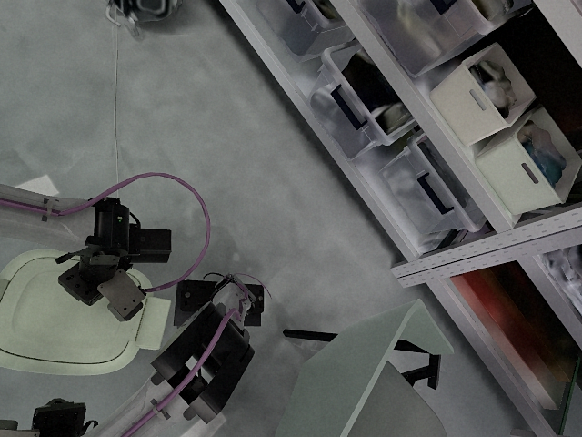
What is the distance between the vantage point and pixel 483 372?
5.690ft

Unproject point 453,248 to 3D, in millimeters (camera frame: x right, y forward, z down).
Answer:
(650, 1379, 122)

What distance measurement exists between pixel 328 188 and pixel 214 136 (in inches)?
22.91

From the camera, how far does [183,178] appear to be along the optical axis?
1.330 meters

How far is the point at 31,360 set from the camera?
629mm

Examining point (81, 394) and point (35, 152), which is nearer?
point (81, 394)

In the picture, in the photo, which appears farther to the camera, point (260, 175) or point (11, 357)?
point (260, 175)

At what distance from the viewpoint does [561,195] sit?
113.0 cm

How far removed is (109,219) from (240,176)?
997mm

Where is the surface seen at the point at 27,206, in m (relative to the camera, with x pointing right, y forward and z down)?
(-0.290, 0.386, -0.014)

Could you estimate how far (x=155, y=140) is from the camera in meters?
1.330

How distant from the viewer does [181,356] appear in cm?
37.9

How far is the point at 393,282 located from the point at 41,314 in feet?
4.568

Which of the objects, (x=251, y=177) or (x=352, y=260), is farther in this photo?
(x=352, y=260)

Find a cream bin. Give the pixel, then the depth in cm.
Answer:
(478, 96), 110.0 cm

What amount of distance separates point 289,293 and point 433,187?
0.699 m

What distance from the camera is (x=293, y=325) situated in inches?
52.58

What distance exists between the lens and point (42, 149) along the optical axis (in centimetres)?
113.4
